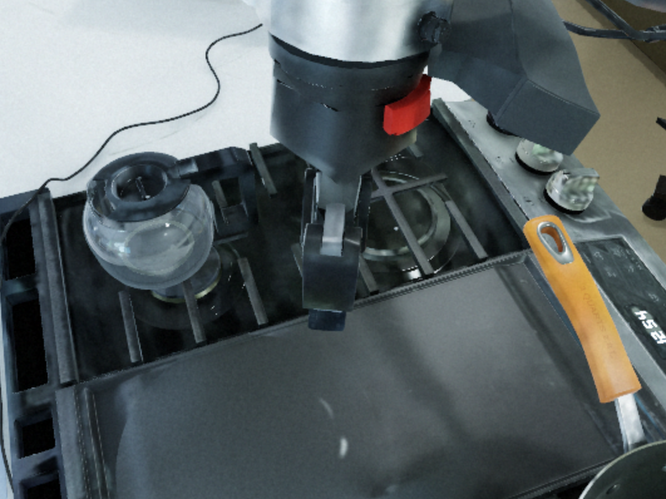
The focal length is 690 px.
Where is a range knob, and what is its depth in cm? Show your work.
Position in the image: (575, 188)
Endpoints: (546, 189), (593, 189)
Apparent size = 593 - 546 = 47 px
Real size: about 5.4 cm
Depth = focal length * real size / apparent size = 690 * 5.4 / 47 = 79.3 cm
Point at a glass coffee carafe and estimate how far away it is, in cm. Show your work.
Position in the image: (152, 243)
Endpoints: (83, 224), (258, 214)
Apparent size = sqrt((258 - 83)^2 + (224 - 214)^2) = 175 px
Real size: about 16.8 cm
Depth = focal length * real size / apparent size = 690 * 16.8 / 175 = 66.2 cm
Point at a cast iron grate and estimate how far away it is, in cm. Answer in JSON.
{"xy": [519, 218], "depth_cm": 73.4}
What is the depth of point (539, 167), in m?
0.810
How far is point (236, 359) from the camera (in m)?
0.636
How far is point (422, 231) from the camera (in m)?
0.781
